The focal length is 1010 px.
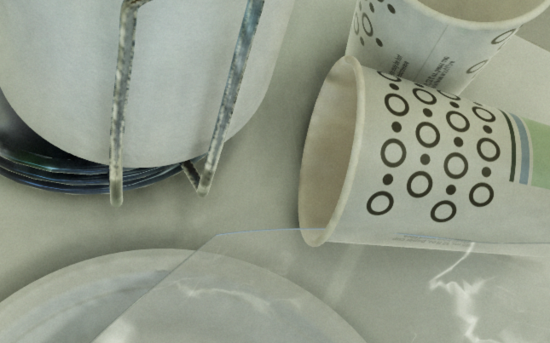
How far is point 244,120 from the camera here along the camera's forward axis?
0.462 metres

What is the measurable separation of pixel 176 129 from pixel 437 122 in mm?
114

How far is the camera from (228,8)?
354 mm

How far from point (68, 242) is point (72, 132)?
0.069m

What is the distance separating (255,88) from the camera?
0.439 m

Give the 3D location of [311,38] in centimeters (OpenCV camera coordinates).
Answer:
(2.0, -7.2, 54.5)

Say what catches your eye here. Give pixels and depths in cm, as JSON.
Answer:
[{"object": "tipped paper cup", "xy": [486, 184], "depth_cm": 44.6}]

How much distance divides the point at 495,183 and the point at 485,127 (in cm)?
2.6

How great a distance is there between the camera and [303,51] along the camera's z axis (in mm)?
541

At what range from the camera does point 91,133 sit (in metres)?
0.425

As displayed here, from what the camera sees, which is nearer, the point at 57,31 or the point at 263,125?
the point at 57,31

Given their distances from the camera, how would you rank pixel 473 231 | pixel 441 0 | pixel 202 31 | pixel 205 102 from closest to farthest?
1. pixel 202 31
2. pixel 205 102
3. pixel 473 231
4. pixel 441 0

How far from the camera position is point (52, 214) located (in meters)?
0.481

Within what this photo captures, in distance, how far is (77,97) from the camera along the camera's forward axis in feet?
1.317

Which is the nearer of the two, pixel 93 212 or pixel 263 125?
pixel 93 212

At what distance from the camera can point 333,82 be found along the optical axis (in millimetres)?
491

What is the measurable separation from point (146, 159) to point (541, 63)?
0.242 meters

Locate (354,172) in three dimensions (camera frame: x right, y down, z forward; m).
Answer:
(0.033, 0.000, 0.426)
